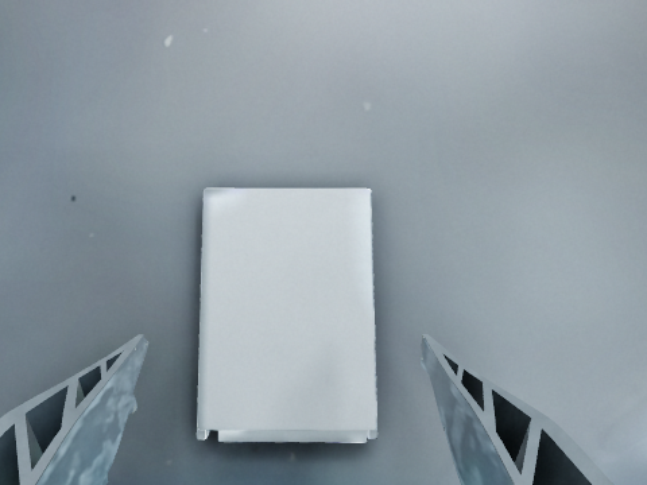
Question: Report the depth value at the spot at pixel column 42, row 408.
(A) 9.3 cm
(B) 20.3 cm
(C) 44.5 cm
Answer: (A)

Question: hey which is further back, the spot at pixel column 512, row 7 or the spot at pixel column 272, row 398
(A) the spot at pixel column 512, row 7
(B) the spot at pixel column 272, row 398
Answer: (A)

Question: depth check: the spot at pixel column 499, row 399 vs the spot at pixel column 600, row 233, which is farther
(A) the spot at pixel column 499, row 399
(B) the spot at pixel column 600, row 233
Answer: (B)

